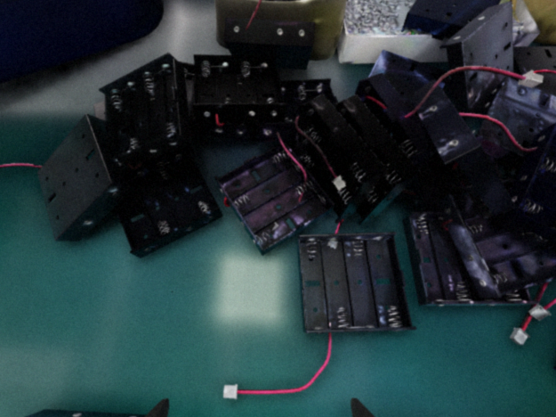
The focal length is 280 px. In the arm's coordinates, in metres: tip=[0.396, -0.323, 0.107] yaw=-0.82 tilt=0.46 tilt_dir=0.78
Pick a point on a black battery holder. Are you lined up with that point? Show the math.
Black battery holder: pixel (69, 205)
Spot straight below the gripper: (262, 375)
Error right in the image ≈ -0.123 m
Error up in the image ≈ 0.097 m
Image right, in the arm's axes = (cos(yaw), sin(yaw)) = (cos(-0.82), sin(-0.82)) = (0.682, -0.731)
Image up, in the arm's axes = (-sin(yaw), cos(yaw)) = (0.731, 0.682)
Move = error right × image right + error up × image up = -0.123 × (0.682, -0.731) + 0.097 × (0.731, 0.682) = (-0.013, 0.156) m
Goal = tip + move = (0.396, -0.323) + (-0.013, 0.156) = (0.383, -0.167) m
Length of the move = √((-0.013)² + 0.156²) = 0.157 m
Lined up (within 0.02 m)? 0.157 ≥ 0.02, so no
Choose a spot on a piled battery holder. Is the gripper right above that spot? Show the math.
Piled battery holder: pixel (185, 217)
Spot straight below the gripper: (262, 375)
Error right in the image ≈ -0.055 m
Error up in the image ≈ 0.098 m
Image right, in the arm's axes = (cos(yaw), sin(yaw)) = (cos(-0.82), sin(-0.82)) = (0.682, -0.731)
Image up, in the arm's axes = (-sin(yaw), cos(yaw)) = (0.731, 0.682)
Move = error right × image right + error up × image up = -0.055 × (0.682, -0.731) + 0.098 × (0.731, 0.682) = (0.034, 0.107) m
Goal = tip + move = (0.396, -0.323) + (0.034, 0.107) = (0.430, -0.216) m
Length of the move = √(0.034² + 0.107²) = 0.112 m
Lined up (within 0.02 m)? 0.112 ≥ 0.02, so no
